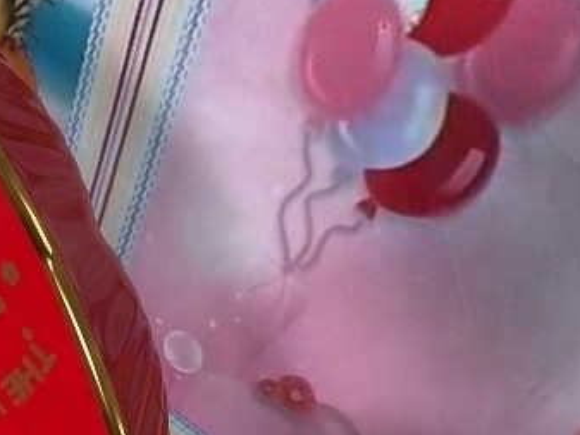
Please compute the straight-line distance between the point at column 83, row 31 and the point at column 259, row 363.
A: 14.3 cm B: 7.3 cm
B
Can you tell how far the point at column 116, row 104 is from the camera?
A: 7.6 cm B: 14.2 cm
B
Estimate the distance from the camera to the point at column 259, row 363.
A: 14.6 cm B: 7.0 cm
A
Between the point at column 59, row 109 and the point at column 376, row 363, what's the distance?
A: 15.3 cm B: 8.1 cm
B
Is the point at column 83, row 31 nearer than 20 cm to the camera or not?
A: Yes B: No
A
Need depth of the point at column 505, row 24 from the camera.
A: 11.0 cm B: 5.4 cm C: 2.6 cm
A
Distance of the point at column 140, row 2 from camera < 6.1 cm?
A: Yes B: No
B
